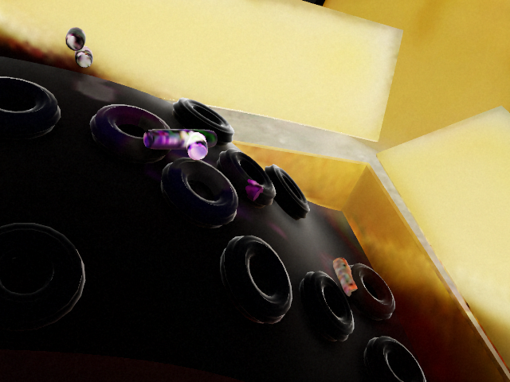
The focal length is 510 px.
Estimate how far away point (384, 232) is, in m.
0.492
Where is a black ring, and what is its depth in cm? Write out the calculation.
Position in the image: (219, 206)
Edge pixels: (168, 163), (228, 222)
Span in the image = sqrt((228 - 168)**2 + (222 - 163)**2) = 84 px
True span ~ 5.0 cm
Distance from the camera = focal length * true span / span in the image = 510 * 5.0 / 84 = 30.4 cm
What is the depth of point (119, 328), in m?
0.237
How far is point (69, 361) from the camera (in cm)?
22.5
